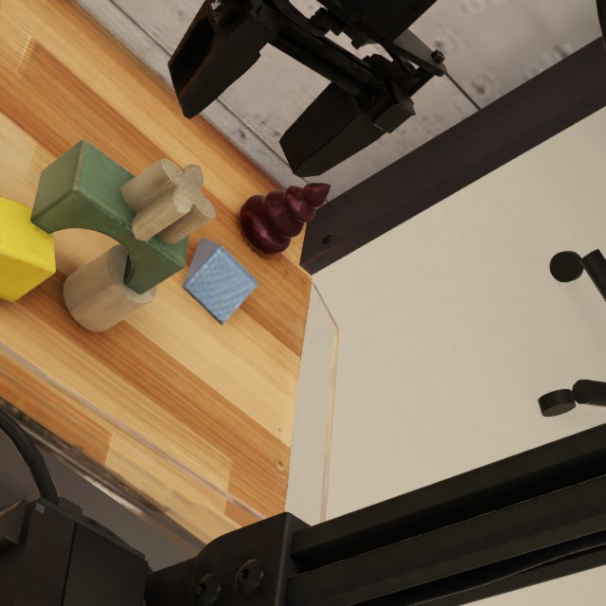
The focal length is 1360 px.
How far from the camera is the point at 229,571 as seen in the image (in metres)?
0.317

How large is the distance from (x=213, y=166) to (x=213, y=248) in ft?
0.253

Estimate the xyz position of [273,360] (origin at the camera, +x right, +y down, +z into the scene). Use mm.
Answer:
(-15, 29, 690)

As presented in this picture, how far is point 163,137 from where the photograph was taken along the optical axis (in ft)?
2.298

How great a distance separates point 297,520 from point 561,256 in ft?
7.102

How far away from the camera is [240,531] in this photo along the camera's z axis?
0.322 m

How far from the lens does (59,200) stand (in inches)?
21.15

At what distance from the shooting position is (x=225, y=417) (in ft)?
2.099

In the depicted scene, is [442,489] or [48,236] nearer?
[442,489]

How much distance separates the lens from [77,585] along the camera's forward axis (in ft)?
1.029

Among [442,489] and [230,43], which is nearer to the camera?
[442,489]

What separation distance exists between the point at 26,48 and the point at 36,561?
1.276ft

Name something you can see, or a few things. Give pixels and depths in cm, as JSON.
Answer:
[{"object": "blue block", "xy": [225, 285], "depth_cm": 66.5}, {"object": "natural wood cylinder", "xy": [90, 301], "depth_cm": 58.0}, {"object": "green arch block", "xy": [87, 182], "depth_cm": 54.0}, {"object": "dark red tiered cone", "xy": [264, 226], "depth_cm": 71.2}]

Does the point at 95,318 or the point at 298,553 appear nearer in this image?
the point at 298,553

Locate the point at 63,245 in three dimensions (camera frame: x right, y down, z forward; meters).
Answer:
(-0.107, -0.026, 0.604)

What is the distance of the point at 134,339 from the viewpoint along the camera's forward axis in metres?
0.614

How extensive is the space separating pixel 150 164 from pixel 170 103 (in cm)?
5.3

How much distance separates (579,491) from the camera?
0.850ft
